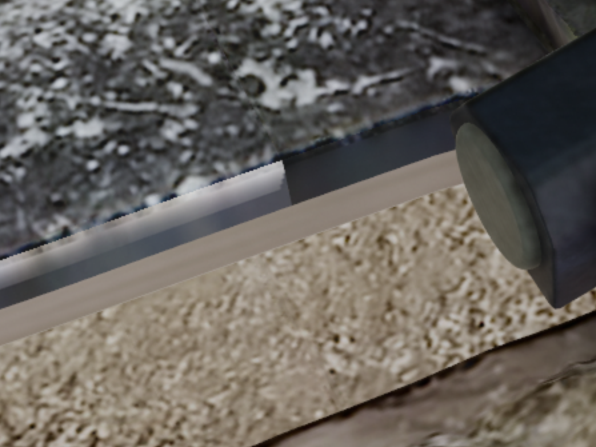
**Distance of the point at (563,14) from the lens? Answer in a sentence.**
In this image, the depth of the point at (563,14) is roughly 109.3 cm.

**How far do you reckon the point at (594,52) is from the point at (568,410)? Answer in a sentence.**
The direct distance between the point at (594,52) and the point at (568,410) works out to 12.4 cm.

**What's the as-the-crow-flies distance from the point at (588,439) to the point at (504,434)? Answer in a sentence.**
The real-world distance between the point at (588,439) and the point at (504,434) is approximately 3.1 cm.

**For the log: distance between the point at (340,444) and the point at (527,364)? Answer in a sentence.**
The direct distance between the point at (340,444) and the point at (527,364) works out to 7.2 cm.

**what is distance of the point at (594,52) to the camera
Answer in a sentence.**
The z-distance from the camera to the point at (594,52) is 102.4 cm.

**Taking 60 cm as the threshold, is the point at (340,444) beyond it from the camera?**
Yes

